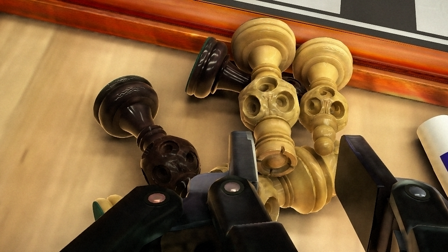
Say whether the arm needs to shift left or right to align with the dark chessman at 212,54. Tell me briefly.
The dark chessman at 212,54 lies to the gripper's left.
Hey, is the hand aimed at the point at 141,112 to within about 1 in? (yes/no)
no
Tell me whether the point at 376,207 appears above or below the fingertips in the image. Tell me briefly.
The point at 376,207 appears below the fingertips in the image.
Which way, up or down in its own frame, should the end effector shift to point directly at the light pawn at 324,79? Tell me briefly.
You'd move up.
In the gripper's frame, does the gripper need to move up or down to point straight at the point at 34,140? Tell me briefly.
It's down.
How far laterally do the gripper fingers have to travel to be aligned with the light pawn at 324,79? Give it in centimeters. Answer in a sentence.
Compared with the fingertips, the light pawn at 324,79 sits off to the side by 2.1 cm to the right.
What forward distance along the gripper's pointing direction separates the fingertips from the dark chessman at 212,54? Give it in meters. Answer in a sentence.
Moving straight along its axis, the tool tip reaches the level of the dark chessman at 212,54 after 0.058 m.
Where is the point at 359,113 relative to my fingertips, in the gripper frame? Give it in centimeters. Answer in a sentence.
It's 4.3 cm to the right, 1.2 cm down and 7.1 cm forward in the gripper's frame.
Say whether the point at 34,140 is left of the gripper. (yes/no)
yes
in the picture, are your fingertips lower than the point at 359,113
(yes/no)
Yes.
